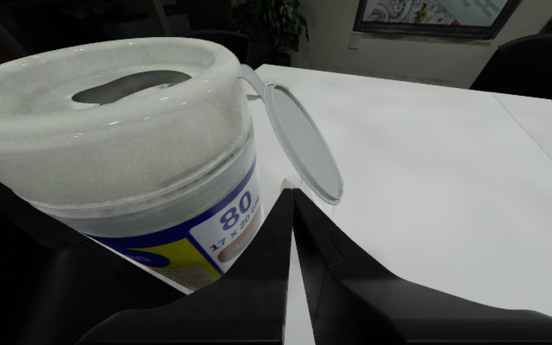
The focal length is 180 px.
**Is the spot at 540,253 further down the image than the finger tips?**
Yes

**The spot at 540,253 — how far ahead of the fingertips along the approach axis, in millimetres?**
Approx. 66 mm

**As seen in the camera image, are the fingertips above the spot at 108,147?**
No

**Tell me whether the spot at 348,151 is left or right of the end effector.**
Right

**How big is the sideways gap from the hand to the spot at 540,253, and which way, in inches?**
Right: 12.8 in

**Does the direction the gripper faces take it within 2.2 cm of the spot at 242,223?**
No

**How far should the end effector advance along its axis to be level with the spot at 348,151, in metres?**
Approx. 0.255 m

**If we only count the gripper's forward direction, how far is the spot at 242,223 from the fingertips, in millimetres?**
Approx. 7 mm

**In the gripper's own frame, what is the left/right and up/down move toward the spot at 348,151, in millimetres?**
Right: 138 mm, down: 83 mm

